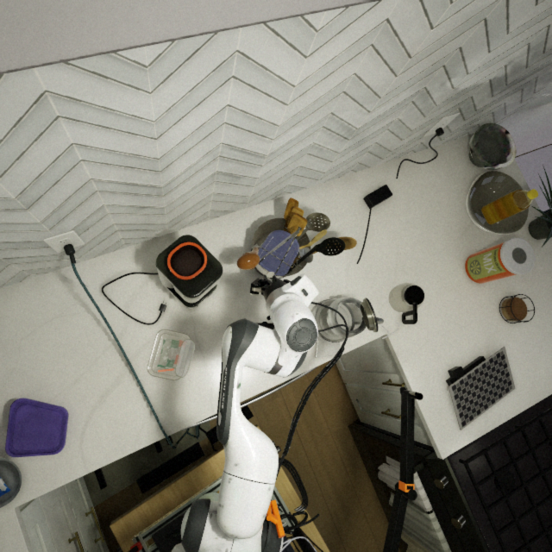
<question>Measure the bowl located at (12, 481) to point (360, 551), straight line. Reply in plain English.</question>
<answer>The real-world distance between the bowl located at (12, 481) and point (360, 551) is approximately 1.87 m.</answer>
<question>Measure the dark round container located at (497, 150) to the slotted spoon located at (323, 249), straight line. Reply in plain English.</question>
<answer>The real-world distance between the dark round container located at (497, 150) and the slotted spoon located at (323, 249) is approximately 1.07 m.</answer>
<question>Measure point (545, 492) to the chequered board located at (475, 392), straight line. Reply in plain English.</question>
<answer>The real-world distance between point (545, 492) and the chequered board located at (475, 392) is approximately 0.47 m.</answer>
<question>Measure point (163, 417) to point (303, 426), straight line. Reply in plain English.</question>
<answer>The real-world distance between point (163, 417) and point (303, 426) is approximately 1.20 m.</answer>
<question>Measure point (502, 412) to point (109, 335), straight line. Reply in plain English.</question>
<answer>The real-world distance between point (502, 412) and point (109, 335) is approximately 1.49 m.</answer>
